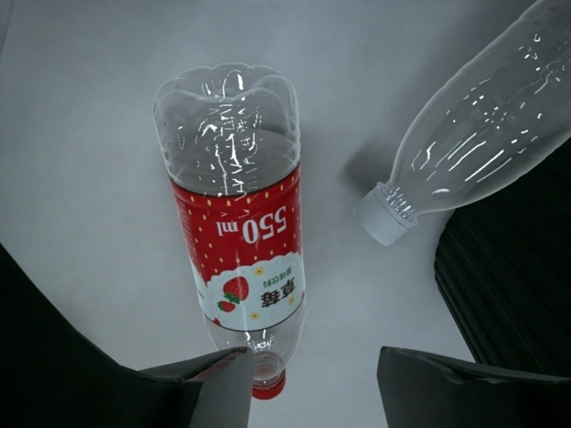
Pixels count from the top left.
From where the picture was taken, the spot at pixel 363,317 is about 340 mm away.
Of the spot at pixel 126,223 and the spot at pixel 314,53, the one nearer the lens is the spot at pixel 314,53.
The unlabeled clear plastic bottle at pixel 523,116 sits 182 mm from the camera.
